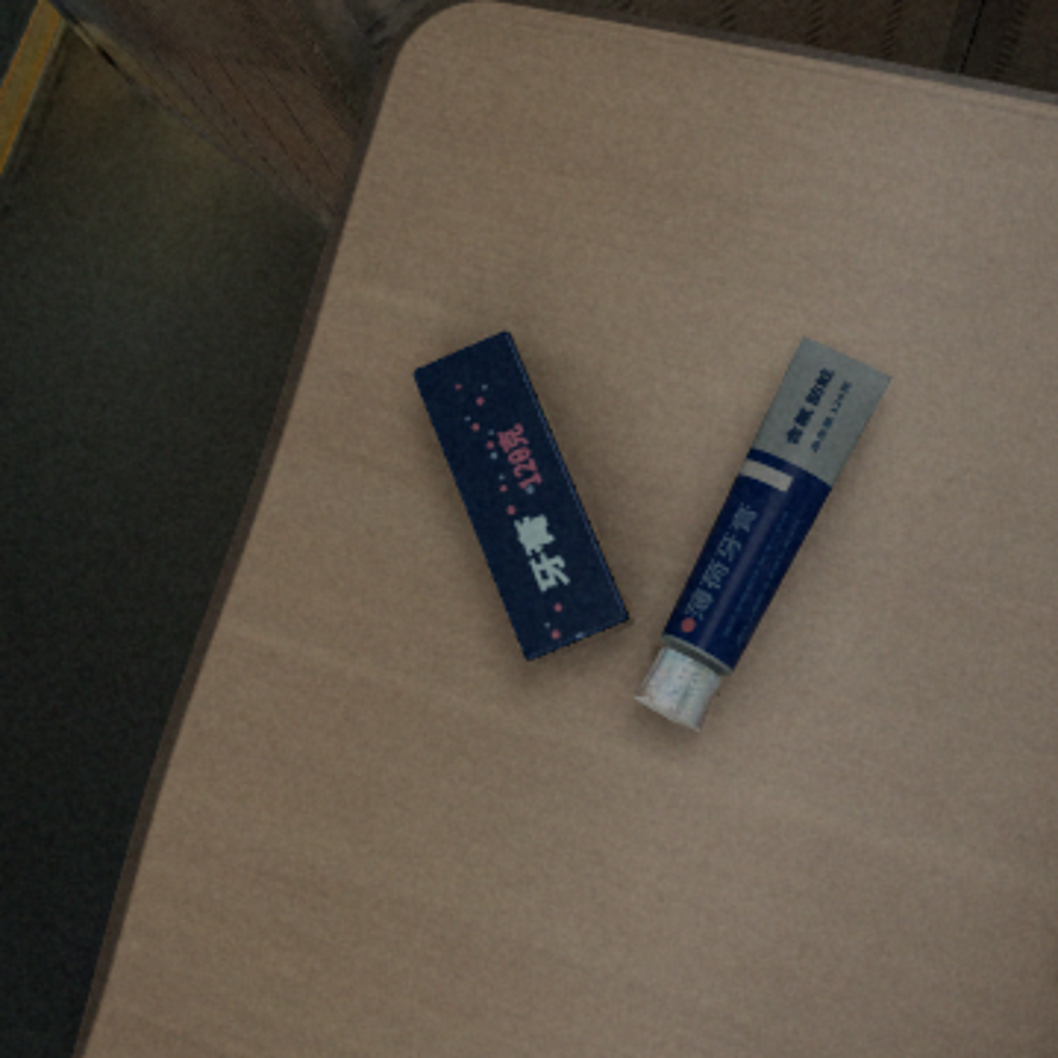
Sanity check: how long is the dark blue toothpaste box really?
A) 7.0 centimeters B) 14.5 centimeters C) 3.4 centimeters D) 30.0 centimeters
B
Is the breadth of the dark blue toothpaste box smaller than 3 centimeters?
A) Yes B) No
B
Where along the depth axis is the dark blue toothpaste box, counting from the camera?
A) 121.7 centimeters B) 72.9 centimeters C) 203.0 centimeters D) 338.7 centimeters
B
